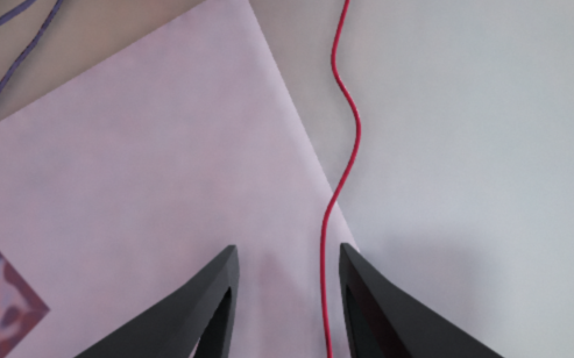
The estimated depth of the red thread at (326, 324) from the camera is 0.129 m.
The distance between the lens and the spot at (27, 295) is 0.136 m.
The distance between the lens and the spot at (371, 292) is 0.073 m.
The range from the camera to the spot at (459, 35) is 0.147 m.
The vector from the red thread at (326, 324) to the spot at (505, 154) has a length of 0.118 m.
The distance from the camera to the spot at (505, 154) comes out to 0.144 m.
